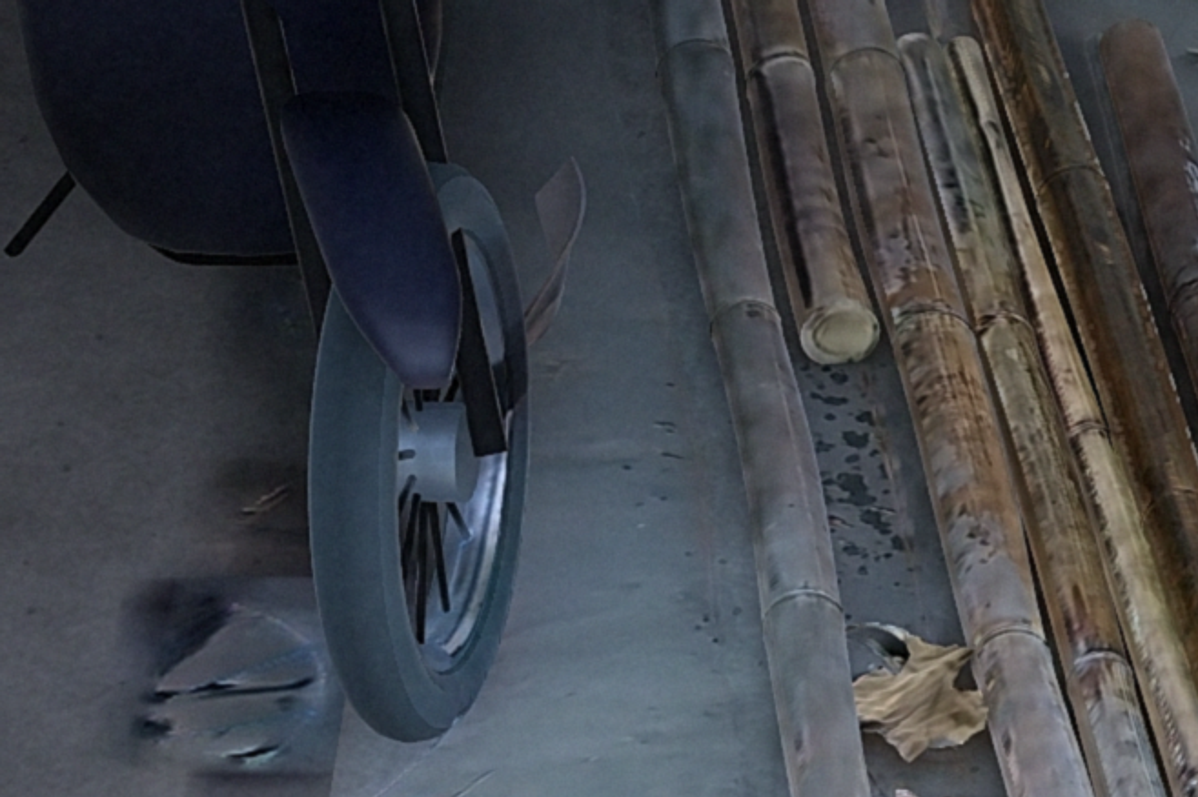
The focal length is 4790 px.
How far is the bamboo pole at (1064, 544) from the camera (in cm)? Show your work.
True size ≈ 6.2 cm
Endpoints: (1032, 554), (1095, 535)
Apparent size = √((1095 - 1032)² + (554 - 535)²) = 66 px
Depth = focal length · true size / apparent size = 4790 · 6.2 / 66 = 450.0 cm
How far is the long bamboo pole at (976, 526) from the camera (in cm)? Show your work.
True size ≈ 7.8 cm
Endpoints: (939, 536), (1019, 515)
Apparent size = √((1019 - 939)² + (536 - 515)²) = 83 px
Depth = focal length · true size / apparent size = 4790 · 7.8 / 83 = 450.1 cm
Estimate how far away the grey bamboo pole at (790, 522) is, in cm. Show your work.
True size ≈ 7.2 cm
Endpoints: (751, 529), (826, 516)
Apparent size = √((826 - 751)² + (529 - 516)²) = 76 px
Depth = focal length · true size / apparent size = 4790 · 7.2 / 76 = 453.8 cm
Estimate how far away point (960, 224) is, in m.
4.906
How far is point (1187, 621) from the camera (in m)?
4.380
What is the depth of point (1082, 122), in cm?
501.6
